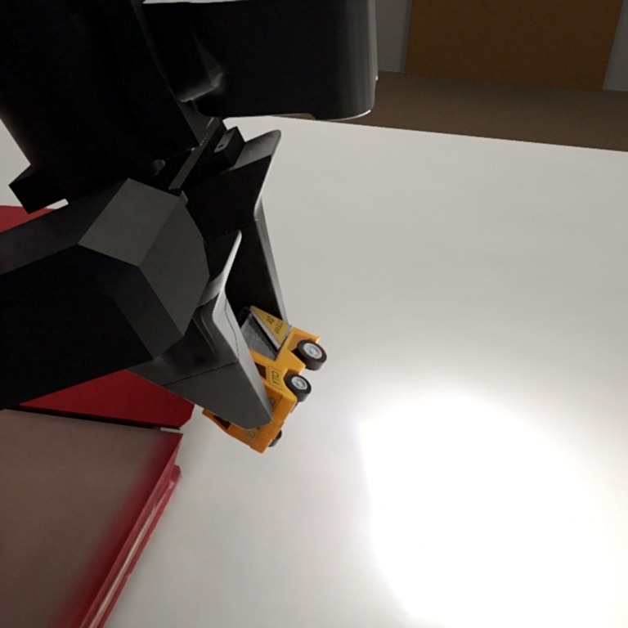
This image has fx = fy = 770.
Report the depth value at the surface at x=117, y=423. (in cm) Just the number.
32

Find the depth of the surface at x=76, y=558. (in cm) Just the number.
25

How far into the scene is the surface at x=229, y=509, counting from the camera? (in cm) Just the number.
29

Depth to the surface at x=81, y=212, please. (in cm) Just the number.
17

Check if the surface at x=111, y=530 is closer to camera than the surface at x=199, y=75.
No.

